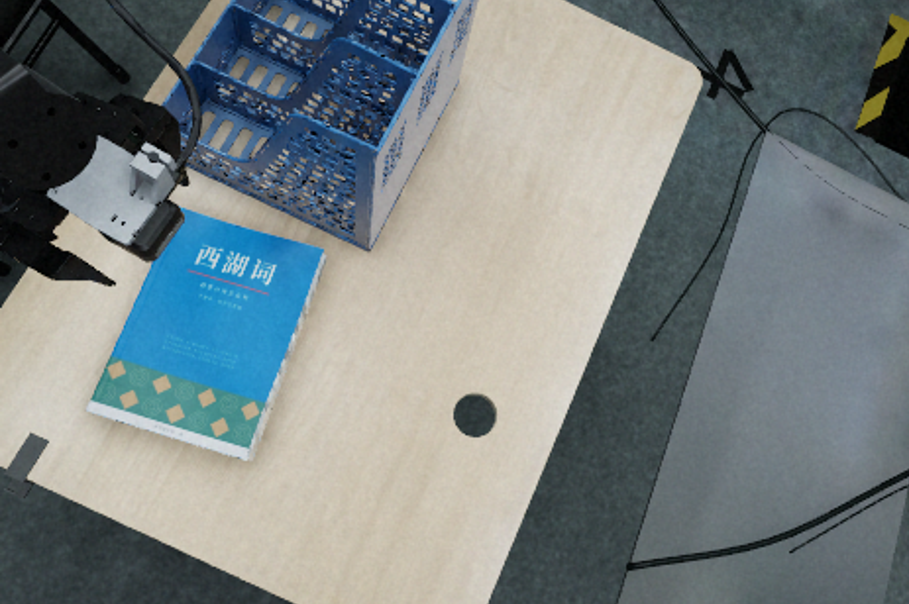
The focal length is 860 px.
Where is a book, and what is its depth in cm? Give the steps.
Pixel: (230, 359)
Opposite edges: (168, 437), (246, 227)
Apparent span = sqrt((246 - 168)**2 + (437 - 227)**2) = 224 px
Physical span ~ 23.3 cm
Distance = focal length * physical span / apparent span = 860 * 23.3 / 224 = 89.5 cm
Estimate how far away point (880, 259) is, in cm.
176.0
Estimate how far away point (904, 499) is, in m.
1.619
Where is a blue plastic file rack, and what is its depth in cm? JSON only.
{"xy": [372, 210], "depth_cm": 86.8}
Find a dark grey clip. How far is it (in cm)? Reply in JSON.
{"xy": [18, 477], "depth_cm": 86.7}
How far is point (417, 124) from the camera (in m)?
0.899
